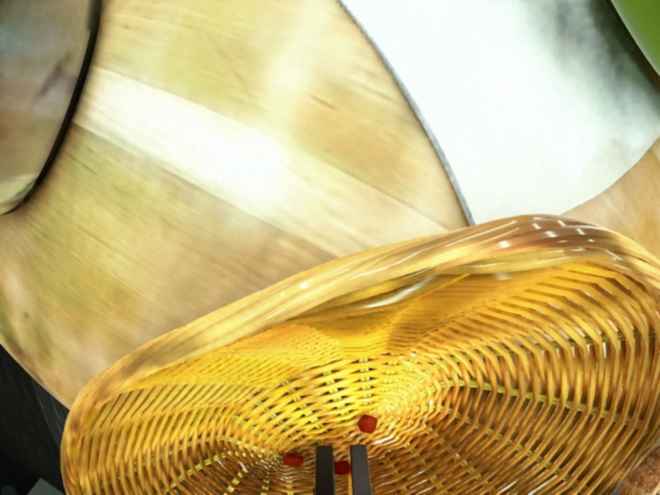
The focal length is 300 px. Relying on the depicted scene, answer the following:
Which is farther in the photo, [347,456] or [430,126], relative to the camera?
[347,456]

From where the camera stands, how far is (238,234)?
0.10 m

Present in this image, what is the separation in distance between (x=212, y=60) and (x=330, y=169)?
0.196 ft

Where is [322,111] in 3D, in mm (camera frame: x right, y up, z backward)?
(-2, 45, -94)

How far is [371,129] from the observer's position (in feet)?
0.31

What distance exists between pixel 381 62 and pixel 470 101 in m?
0.03

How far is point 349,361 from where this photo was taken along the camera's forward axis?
0.11m

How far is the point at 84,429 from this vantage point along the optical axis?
54mm

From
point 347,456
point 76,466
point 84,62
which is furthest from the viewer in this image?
point 347,456

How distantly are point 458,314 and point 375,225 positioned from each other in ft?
0.14

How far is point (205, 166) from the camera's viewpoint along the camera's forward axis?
97 mm

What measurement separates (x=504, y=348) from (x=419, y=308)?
50mm

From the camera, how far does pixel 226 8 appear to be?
0.08 meters

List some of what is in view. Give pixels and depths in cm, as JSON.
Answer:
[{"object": "wicker basket", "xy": [307, 321], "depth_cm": 4.6}]

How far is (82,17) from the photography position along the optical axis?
68 millimetres

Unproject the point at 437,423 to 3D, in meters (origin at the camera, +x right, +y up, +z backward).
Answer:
(0.050, -0.082, -0.119)

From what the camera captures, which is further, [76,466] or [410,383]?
[410,383]

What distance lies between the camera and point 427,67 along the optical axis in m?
0.09
